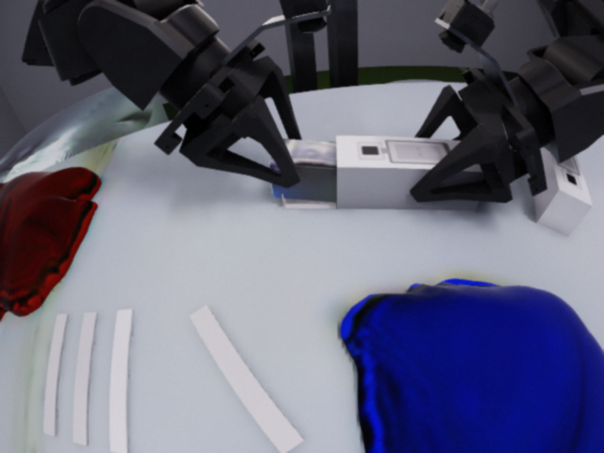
How far is the point at column 369, row 423 to the white strip located at column 243, row 385 in cm? Roughly is fine.
Around 8 cm

How far are the bottle located at column 307, row 162 and the point at column 371, row 442 from each other in cm? Roughly is fine.
Around 19 cm

What depth does the camera see the white strip located at column 243, row 385 at in cm? Roughly is fine.
Around 15 cm

camera to the bottle located at column 307, row 162 distance pls
Answer in cm. Roughly is fine.
Around 21 cm

Which sits in front relative to the camera, the point at column 369, row 423 or the point at column 343, row 85?
The point at column 369, row 423

